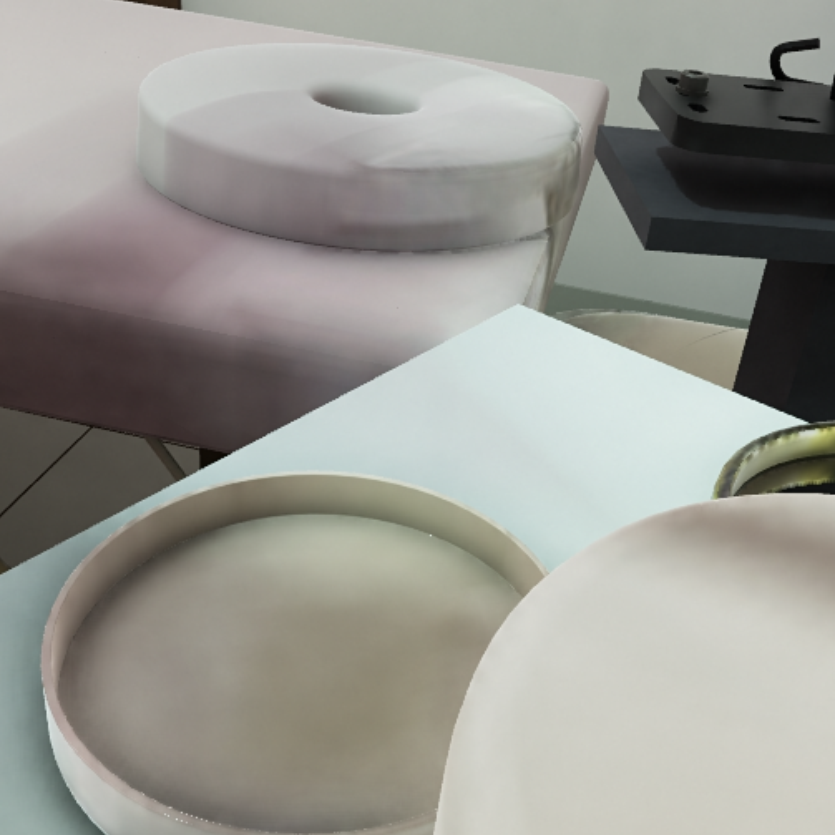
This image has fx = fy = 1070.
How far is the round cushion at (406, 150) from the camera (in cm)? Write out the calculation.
Physical size ≈ 28.2 cm
Opposite edges: (136, 130), (578, 164)
Size in the image = √((578 − 136)² + (164 − 130)²) = 443 px
Depth = focal length × physical size ÷ size in the image = 1070 × 28.2 ÷ 443 = 68.1 cm
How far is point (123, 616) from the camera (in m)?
0.190
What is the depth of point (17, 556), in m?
1.463
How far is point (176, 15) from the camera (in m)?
1.090
